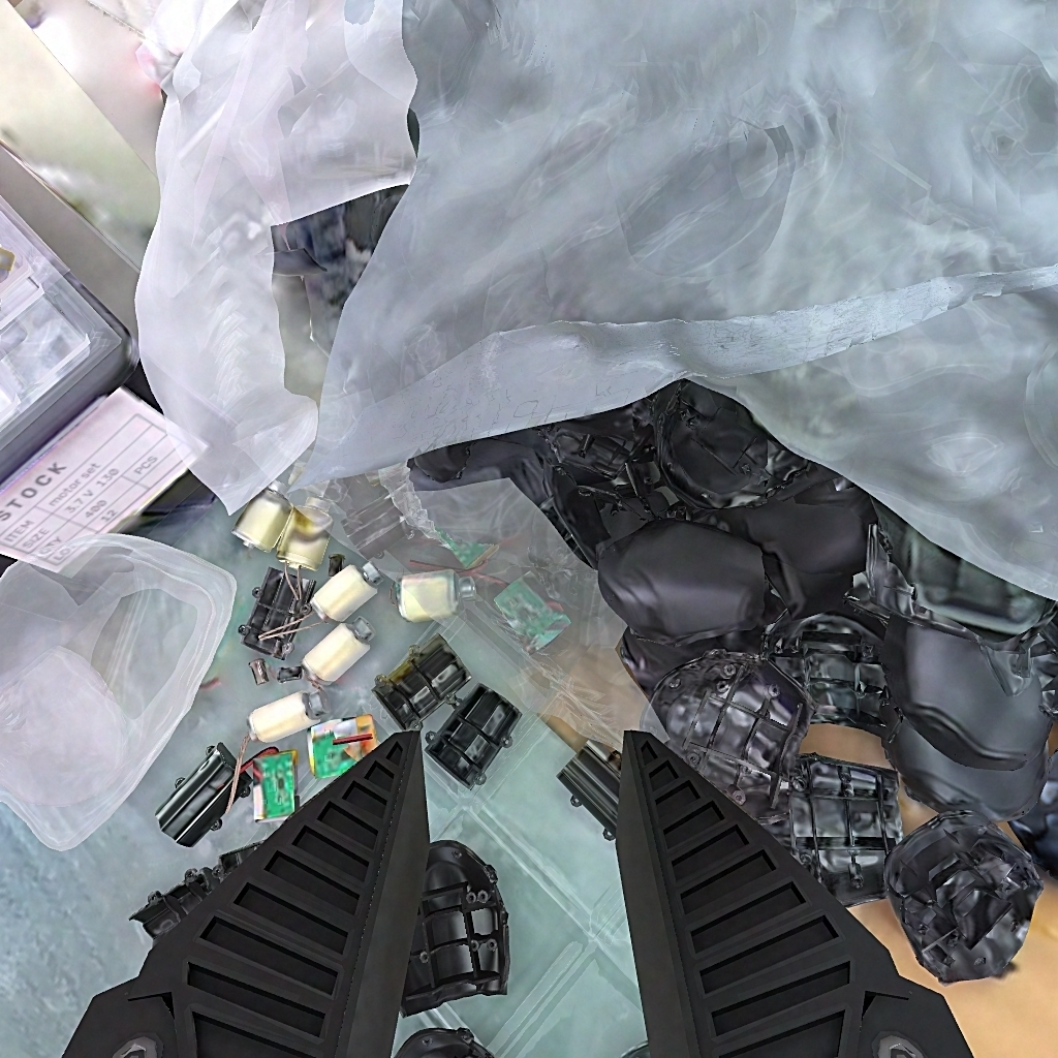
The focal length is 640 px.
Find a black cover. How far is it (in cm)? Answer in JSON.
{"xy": [190, 796], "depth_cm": 28.3}
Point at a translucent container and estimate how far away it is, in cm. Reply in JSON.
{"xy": [114, 704], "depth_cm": 28.8}
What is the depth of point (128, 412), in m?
0.25
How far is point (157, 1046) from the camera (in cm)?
6.6
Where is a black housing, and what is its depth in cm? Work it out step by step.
Location: (695, 586)
Edges: (598, 581), (764, 581)
Size in pixels = 764 − 598 = 166 px
Physical size ≈ 6.0 cm
Depth = focal length × physical size ÷ size in pixels = 640 × 6.0 ÷ 166 = 23.1 cm
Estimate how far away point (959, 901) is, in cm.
23.7
